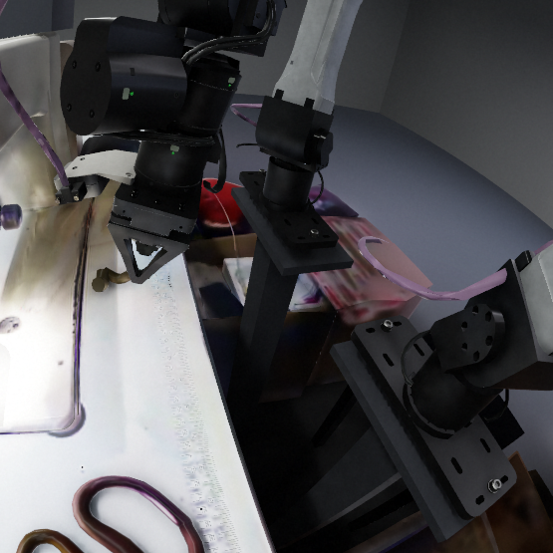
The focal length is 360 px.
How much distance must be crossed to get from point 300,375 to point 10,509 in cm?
93.0

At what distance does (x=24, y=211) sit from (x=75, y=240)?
12.6 cm

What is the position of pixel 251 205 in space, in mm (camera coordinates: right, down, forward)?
(-37, -106, 523)

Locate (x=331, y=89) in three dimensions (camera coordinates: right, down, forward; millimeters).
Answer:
(66, -217, 370)

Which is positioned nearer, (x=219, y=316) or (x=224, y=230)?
(x=219, y=316)

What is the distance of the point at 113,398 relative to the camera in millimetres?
248

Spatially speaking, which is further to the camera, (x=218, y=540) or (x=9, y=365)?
(x=9, y=365)

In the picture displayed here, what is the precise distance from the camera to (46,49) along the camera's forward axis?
0.306 meters

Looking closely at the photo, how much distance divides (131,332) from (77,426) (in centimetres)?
10.4

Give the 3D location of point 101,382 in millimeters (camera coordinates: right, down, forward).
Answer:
(-142, 86, 256)

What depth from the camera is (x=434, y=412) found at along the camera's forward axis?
234 mm

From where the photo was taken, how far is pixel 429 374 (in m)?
0.240

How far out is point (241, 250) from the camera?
1101 mm

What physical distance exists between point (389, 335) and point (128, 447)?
244 millimetres

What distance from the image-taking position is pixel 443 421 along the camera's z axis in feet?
0.763

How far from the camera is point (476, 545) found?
0.510 metres

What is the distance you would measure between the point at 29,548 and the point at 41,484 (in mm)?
51

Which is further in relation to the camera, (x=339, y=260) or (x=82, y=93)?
(x=339, y=260)

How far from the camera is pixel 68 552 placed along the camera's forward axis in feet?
0.463

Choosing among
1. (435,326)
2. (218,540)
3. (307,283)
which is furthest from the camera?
(307,283)

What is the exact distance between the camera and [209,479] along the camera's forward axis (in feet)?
0.712

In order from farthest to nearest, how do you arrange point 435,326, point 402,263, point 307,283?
point 402,263, point 307,283, point 435,326

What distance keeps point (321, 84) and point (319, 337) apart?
703 mm
